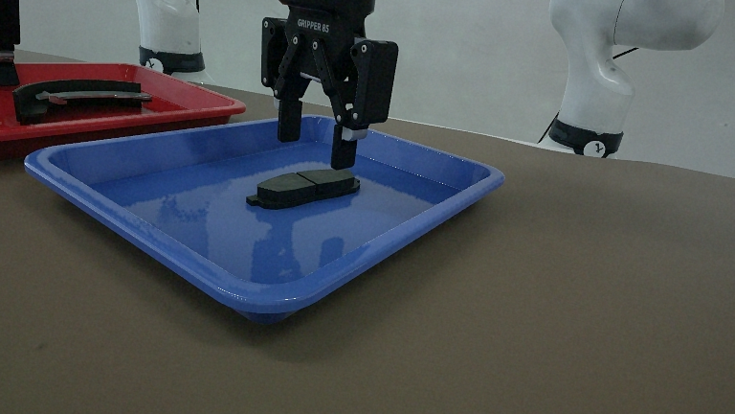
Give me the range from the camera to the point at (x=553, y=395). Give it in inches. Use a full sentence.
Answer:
The camera depth at the point at (x=553, y=395) is 8.5 inches.
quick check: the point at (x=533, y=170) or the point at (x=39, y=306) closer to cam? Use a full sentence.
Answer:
Checking the point at (x=533, y=170) against the point at (x=39, y=306), the one with less depth is the point at (x=39, y=306).
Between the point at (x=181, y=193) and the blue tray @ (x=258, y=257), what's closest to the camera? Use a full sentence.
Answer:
Between the point at (x=181, y=193) and the blue tray @ (x=258, y=257), the one more in the foreground is the blue tray @ (x=258, y=257).
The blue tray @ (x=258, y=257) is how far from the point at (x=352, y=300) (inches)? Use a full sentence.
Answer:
The 3D distance between the point at (x=352, y=300) and the blue tray @ (x=258, y=257) comes to 2.7 inches.
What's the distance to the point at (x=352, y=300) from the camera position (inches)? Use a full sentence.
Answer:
The point at (x=352, y=300) has a depth from the camera of 10.7 inches.
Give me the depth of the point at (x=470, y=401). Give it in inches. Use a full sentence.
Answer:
The depth of the point at (x=470, y=401) is 8.1 inches.
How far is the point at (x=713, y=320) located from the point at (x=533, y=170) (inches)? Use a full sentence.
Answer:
The estimated distance from the point at (x=533, y=170) to the point at (x=713, y=320) is 12.2 inches.
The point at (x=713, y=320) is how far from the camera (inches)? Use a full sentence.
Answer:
The distance between the camera and the point at (x=713, y=320) comes out to 11.8 inches.
